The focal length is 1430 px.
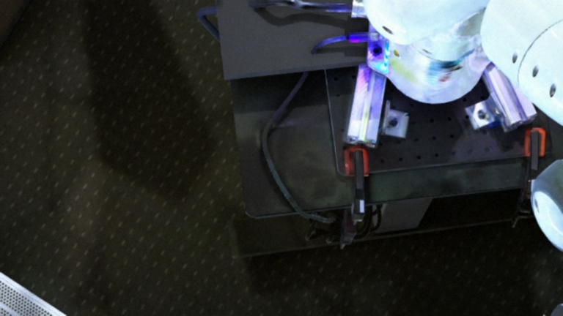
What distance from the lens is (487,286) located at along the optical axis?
8.883 feet

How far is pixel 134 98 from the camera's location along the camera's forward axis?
279.4 centimetres

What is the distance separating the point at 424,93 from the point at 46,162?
1.046m

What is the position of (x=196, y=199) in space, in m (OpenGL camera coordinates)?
(-0.163, -0.080, -2.746)

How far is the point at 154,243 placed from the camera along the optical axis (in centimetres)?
272.5

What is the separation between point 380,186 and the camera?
2006 mm

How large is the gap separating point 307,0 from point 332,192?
0.272 metres

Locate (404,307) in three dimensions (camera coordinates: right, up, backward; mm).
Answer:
(232, -283, -2697)

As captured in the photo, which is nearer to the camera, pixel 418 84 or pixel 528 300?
pixel 418 84

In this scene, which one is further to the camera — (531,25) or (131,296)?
(131,296)

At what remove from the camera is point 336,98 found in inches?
79.61

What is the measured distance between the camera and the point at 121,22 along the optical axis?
2.833 metres

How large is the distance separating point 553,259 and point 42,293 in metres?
0.972

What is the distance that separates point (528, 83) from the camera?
4.944ft

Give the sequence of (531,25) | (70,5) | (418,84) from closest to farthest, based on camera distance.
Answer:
(531,25) → (418,84) → (70,5)

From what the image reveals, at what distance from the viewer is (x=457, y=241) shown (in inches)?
107.41

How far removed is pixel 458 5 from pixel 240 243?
1.122 metres
